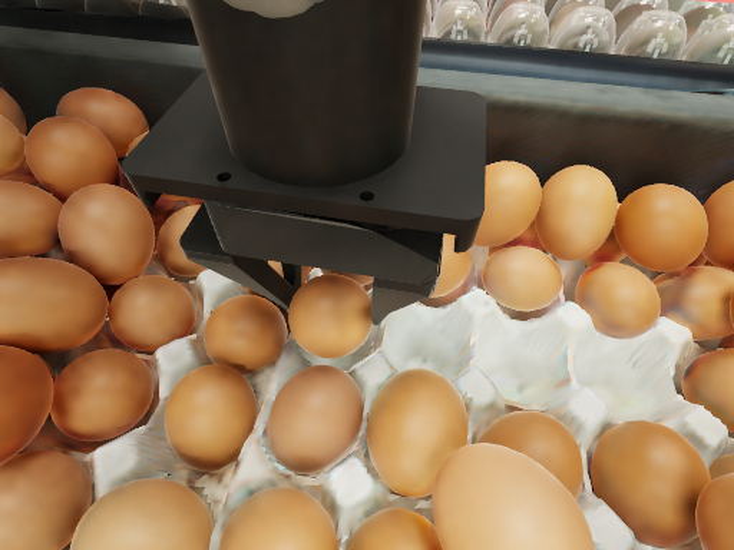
Guess how far the surface at <721, 490> is from the lens.
Around 13.5 cm.

distance from camera to the surface at <374, 301>?
Roughly 15.1 cm from the viewpoint.

Which is the more faraway one, the pinkish-brown egg at <333, 424> or the surface at <360, 209>?
Probably the pinkish-brown egg at <333, 424>.

What depth does the camera see the brown egg at <320, 310> at?
Roughly 17.8 cm.

How much farther off is the surface at <119, 291> than the surface at <380, 168>?
Estimated 9.1 cm.

Estimate how far from the lens the surface at <287, 184> is.
Depth: 11.1 cm.

How much distance separates the camera from the surface at <72, 354>?
About 20.0 cm.

